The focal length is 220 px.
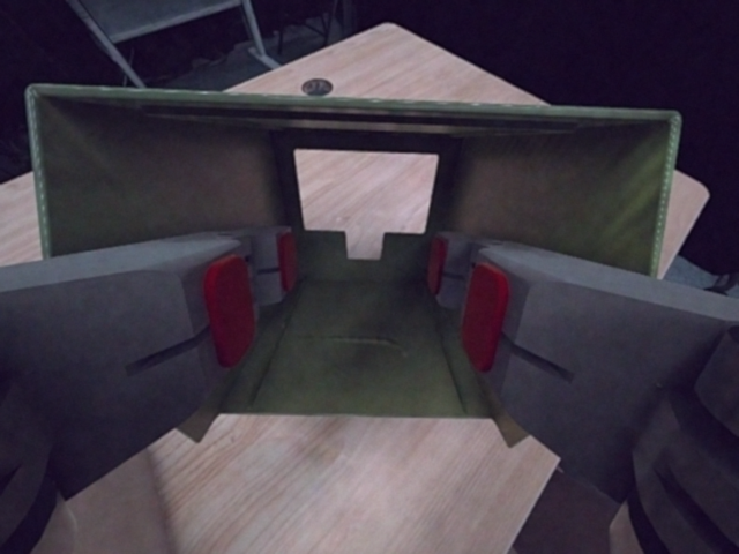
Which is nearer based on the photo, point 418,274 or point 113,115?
point 113,115

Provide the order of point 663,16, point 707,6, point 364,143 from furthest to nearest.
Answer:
point 663,16, point 707,6, point 364,143

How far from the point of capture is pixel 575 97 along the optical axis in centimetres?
89.3

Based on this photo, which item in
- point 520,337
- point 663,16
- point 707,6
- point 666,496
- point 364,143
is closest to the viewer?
point 666,496

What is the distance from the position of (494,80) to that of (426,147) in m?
0.373

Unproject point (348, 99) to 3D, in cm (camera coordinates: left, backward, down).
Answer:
(0.5, -4.7, -3.8)

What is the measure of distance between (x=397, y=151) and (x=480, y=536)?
10.91 inches

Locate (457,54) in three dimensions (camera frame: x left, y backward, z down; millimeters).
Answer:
(-437, -1091, -1099)

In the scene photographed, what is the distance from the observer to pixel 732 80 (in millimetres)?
635

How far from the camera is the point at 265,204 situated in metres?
0.147

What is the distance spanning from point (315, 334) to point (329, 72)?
0.446 m

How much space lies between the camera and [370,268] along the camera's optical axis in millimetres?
207

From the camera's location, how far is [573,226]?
71 millimetres

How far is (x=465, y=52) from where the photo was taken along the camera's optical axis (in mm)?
1058

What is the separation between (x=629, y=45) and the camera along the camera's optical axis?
0.742 meters

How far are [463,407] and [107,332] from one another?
0.439ft

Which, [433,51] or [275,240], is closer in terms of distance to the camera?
[275,240]

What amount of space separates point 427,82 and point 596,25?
95.4cm

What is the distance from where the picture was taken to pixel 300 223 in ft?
0.604

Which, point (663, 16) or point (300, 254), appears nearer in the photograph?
point (300, 254)

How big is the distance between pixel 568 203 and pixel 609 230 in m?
0.017

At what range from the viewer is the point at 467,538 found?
15.4 cm

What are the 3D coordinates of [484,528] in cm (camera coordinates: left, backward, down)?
(-8.2, -15.7, 17.8)
